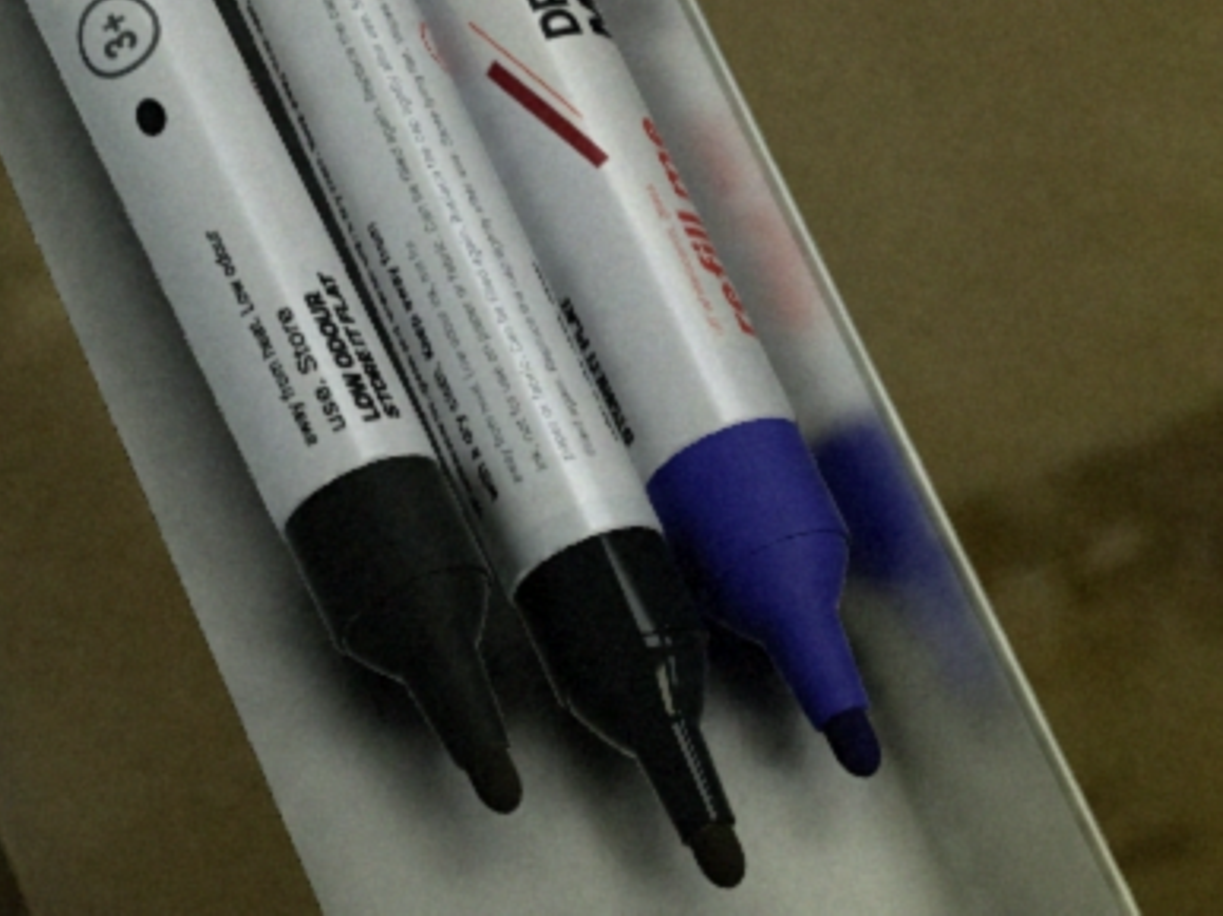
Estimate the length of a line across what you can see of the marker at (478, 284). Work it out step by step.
Real size ≈ 1.5 cm
Endpoints: (387, 328), (534, 259)
Apparent size = √((534 − 387)² + (328 − 259)²) = 162 px
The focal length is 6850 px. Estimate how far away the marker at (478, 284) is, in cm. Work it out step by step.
Depth = focal length × real size ÷ apparent size = 6850 × 1.5 ÷ 162 = 63.4 cm
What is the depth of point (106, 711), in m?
1.505
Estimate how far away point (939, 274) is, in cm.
153.3
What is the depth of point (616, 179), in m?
0.624
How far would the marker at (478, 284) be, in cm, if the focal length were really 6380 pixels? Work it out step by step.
Depth = focal length × real size ÷ apparent size = 6380 × 1.5 ÷ 162 = 59.1 cm
